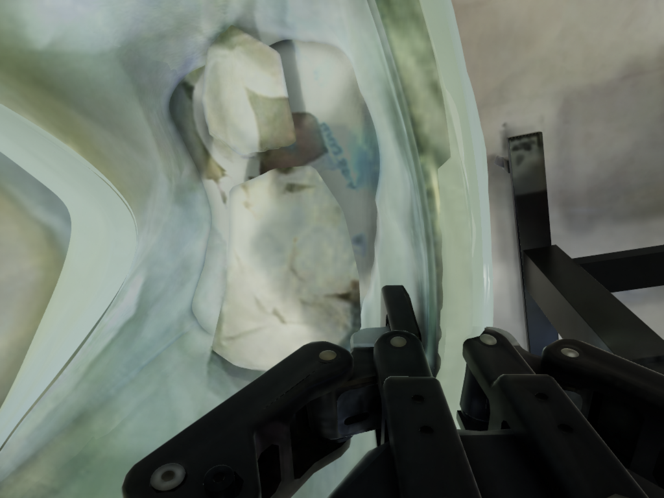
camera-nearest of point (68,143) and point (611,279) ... point (68,143)
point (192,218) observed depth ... 28.1 cm
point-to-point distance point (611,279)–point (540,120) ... 39.9 cm
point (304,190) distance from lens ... 23.2 cm
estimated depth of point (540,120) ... 117.1 cm
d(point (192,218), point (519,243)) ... 100.3 cm
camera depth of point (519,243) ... 114.3 cm
